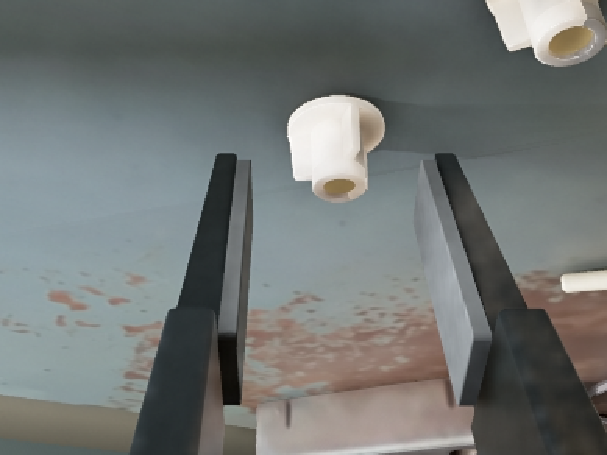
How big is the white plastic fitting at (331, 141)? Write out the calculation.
True span ≈ 2.4 cm
Endpoints: (316, 194), (345, 96)
Span in pixels = √((345 − 316)² + (194 − 96)²) = 102 px
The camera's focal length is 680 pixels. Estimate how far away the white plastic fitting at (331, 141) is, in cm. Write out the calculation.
Distance = focal length × true span ÷ span in pixels = 680 × 2.4 ÷ 102 = 16.0 cm
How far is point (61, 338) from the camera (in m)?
0.282
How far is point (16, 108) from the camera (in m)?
0.163
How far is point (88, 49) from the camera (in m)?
0.147
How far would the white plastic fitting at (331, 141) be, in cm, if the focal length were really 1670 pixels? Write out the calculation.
Distance = focal length × true span ÷ span in pixels = 1670 × 2.4 ÷ 102 = 39.3 cm
